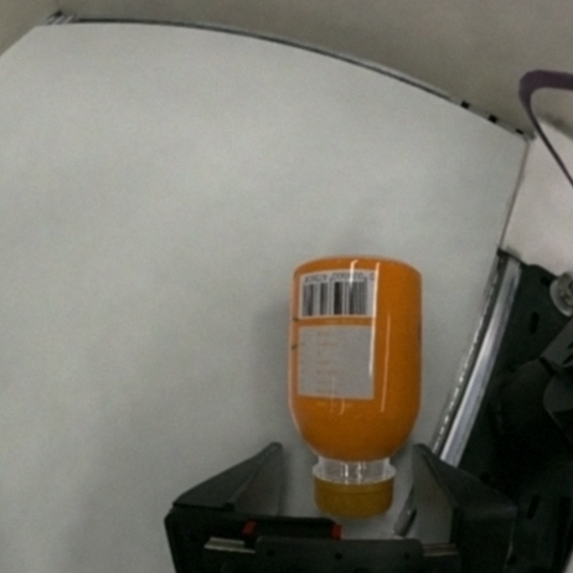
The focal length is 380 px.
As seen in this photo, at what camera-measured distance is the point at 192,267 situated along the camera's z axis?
0.243 m

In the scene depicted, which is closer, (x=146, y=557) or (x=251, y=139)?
(x=146, y=557)

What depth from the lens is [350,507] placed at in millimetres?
148

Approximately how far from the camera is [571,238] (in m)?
0.250

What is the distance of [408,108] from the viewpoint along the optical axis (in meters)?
0.302

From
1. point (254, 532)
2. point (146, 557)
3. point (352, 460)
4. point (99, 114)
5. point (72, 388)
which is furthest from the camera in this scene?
point (99, 114)

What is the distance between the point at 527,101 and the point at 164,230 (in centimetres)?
22.5

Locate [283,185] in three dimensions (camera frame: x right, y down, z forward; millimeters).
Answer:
(-4, -71, 267)

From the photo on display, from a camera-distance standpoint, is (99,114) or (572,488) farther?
(99,114)

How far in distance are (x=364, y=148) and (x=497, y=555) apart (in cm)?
27.3

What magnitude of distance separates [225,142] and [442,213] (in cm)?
17.1

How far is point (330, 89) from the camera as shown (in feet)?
1.019

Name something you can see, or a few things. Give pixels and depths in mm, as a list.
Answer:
- orange plastic bottle (350,356): 150 mm

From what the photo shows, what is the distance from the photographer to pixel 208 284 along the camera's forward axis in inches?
9.37

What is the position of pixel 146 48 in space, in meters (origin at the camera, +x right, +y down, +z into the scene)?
(-0.161, -0.264, 0.356)

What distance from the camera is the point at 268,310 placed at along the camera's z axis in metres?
0.230

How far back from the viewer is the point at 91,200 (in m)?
0.272

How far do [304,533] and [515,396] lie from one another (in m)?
0.134
